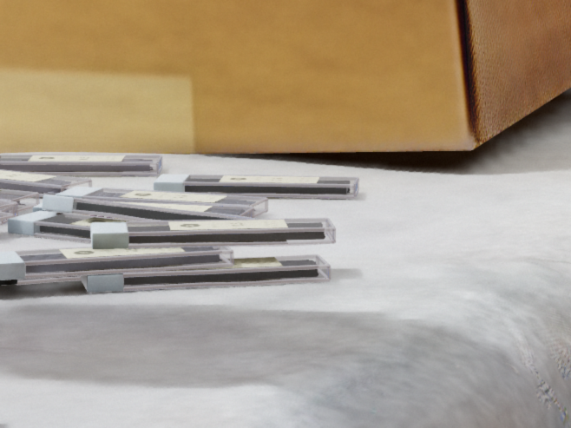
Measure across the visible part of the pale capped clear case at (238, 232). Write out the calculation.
True span ≈ 7.4 cm
Endpoints: (90, 235), (335, 231)
Span in pixels = √((335 − 90)² + (235 − 231)²) = 245 px
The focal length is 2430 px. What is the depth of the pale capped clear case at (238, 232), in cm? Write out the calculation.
Depth = focal length × true span ÷ span in pixels = 2430 × 7.4 ÷ 245 = 73.4 cm
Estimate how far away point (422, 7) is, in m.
0.919
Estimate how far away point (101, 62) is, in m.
0.977
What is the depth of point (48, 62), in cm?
98.6
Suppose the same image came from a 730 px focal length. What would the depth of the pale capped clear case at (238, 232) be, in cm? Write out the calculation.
Depth = focal length × true span ÷ span in pixels = 730 × 7.4 ÷ 245 = 22.0 cm
